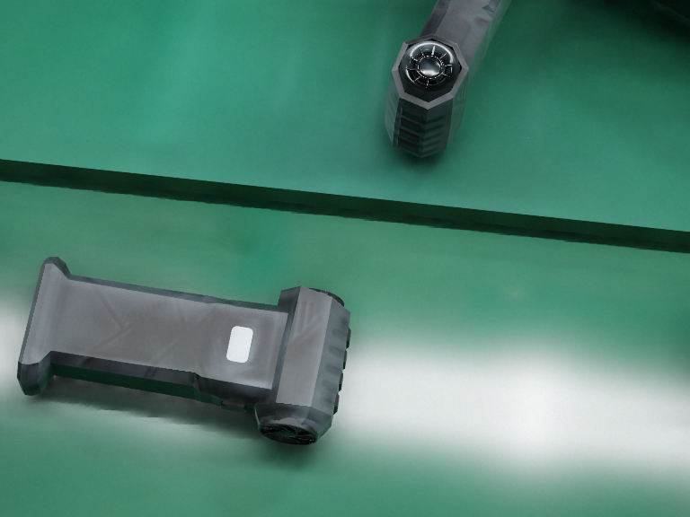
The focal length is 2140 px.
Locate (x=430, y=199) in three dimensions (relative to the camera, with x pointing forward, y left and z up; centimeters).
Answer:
(108.6, -4.4, 3.0)

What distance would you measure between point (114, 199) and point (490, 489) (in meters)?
0.244

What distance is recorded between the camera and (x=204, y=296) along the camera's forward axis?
1.050 meters

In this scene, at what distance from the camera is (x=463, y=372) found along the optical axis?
107.0cm

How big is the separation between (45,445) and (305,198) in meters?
0.182

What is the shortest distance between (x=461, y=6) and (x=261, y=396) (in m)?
0.217

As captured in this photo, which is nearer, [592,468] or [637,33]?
[592,468]

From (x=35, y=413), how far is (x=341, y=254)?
0.572 feet

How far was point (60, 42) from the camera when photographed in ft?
3.655

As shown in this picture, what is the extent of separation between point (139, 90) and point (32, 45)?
62mm

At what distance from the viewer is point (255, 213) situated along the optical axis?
110.0 cm

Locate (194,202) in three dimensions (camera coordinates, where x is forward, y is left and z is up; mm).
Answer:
(1101, 78, 29)

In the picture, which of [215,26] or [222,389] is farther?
[215,26]

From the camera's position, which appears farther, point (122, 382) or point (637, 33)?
point (637, 33)

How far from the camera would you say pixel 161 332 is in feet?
3.409

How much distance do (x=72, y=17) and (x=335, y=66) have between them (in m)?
0.141

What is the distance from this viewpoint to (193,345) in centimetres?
103.7

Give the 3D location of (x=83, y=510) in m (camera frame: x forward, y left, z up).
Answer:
(1.037, 0.127, -0.122)

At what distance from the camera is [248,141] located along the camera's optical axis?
3.594 ft

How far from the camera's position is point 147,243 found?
109.1cm

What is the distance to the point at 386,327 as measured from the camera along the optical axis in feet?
3.536
